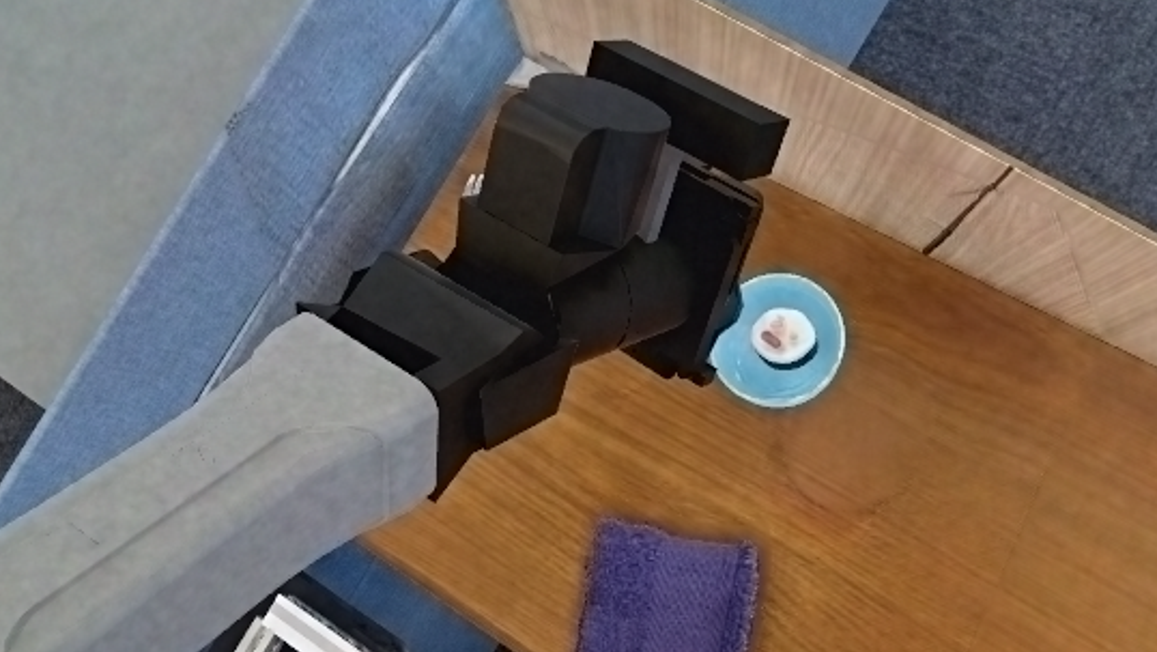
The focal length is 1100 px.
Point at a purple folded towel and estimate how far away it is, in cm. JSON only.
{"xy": [684, 638], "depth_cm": 66.4}
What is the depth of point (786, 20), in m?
1.24
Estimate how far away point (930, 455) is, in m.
0.67
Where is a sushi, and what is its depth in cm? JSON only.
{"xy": [786, 343], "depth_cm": 60.4}
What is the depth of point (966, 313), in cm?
67.6
